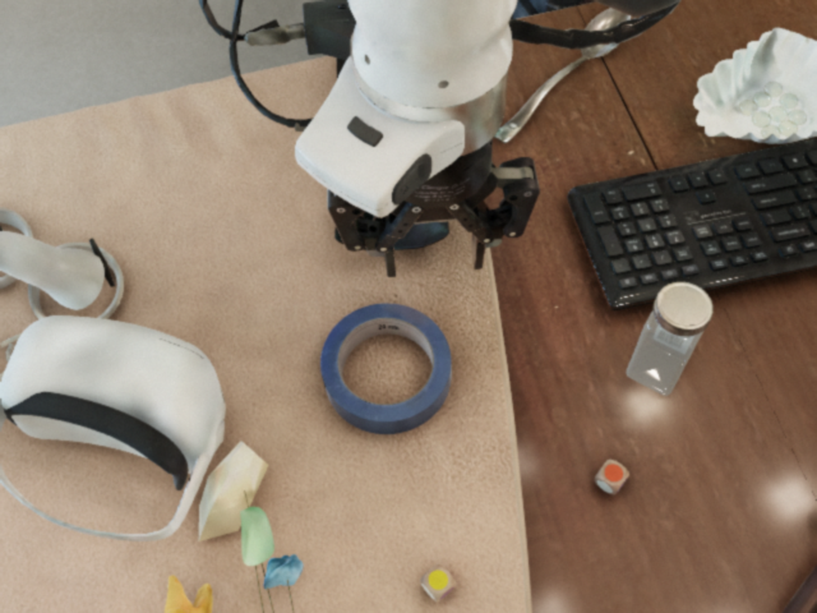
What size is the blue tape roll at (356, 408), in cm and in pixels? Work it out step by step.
Actual size ≈ 11.3 cm
Edge pixels: (386, 302), (386, 433)
Apparent size = 433 - 302 = 131 px
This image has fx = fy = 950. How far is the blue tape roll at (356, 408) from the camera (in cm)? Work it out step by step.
Depth = focal length * actual size / apparent size = 950 * 11.3 / 131 = 81.9 cm
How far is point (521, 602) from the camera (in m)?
0.719
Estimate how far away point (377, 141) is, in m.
0.514
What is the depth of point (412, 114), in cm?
50.9
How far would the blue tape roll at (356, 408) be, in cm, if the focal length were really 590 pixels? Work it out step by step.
Depth = focal length * actual size / apparent size = 590 * 11.3 / 131 = 50.9 cm
